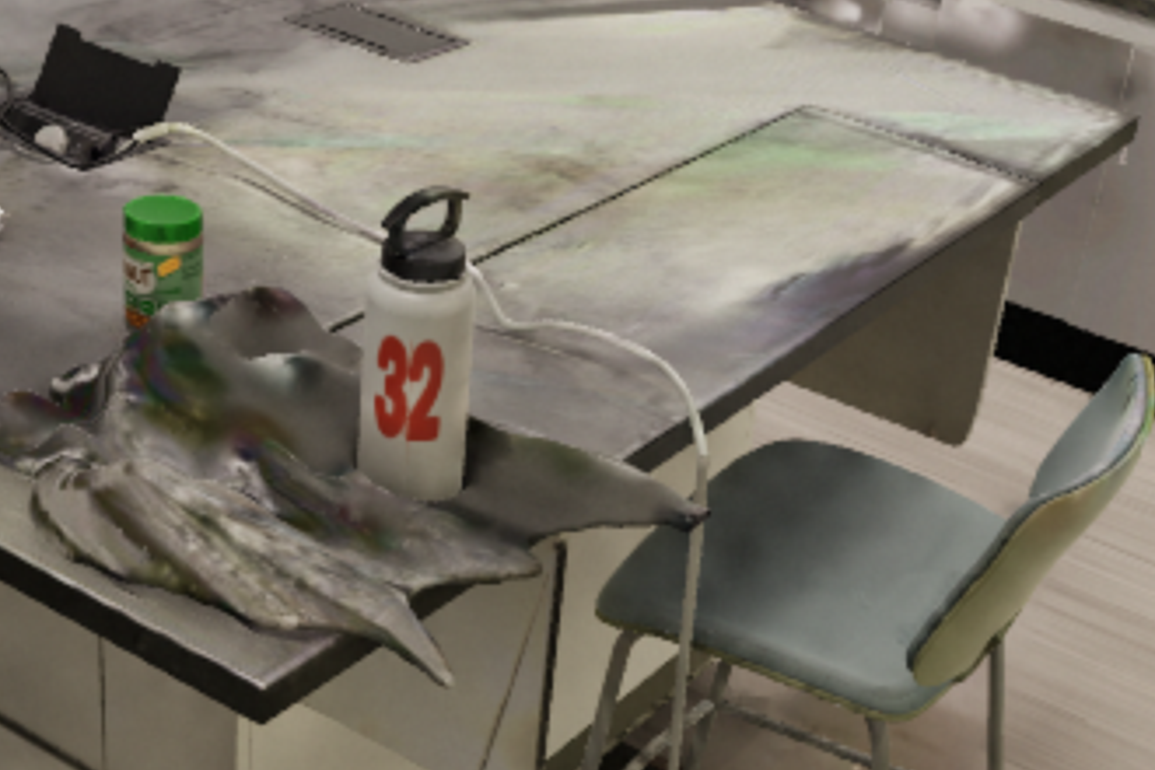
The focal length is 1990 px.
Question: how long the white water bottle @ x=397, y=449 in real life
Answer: Approx. 27 cm.

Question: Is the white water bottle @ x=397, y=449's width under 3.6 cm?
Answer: No.

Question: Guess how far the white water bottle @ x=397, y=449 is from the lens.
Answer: Approx. 168 cm.

